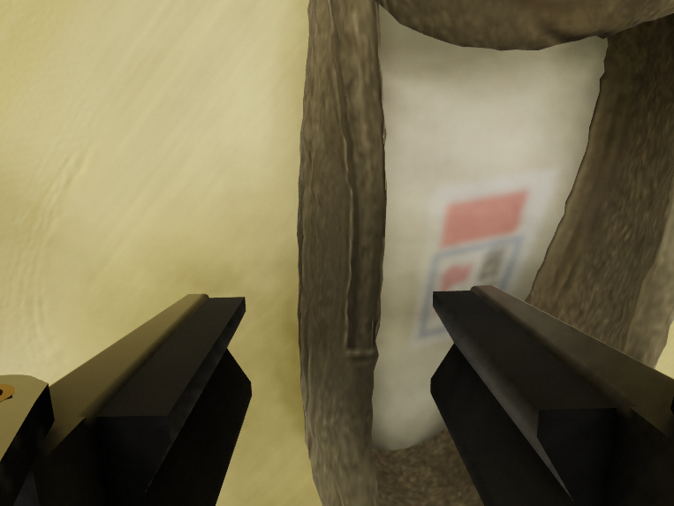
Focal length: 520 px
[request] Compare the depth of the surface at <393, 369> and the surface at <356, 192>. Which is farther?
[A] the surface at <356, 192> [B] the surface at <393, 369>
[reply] B
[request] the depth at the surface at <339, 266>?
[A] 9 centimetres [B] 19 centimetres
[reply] A
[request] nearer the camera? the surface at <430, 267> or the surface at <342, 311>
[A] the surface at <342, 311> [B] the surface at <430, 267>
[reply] A
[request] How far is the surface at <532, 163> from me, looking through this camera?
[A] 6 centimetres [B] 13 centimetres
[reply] B
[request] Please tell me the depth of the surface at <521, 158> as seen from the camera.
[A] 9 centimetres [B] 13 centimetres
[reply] B
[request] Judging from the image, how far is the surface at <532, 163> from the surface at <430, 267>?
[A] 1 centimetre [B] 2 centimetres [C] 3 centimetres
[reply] C
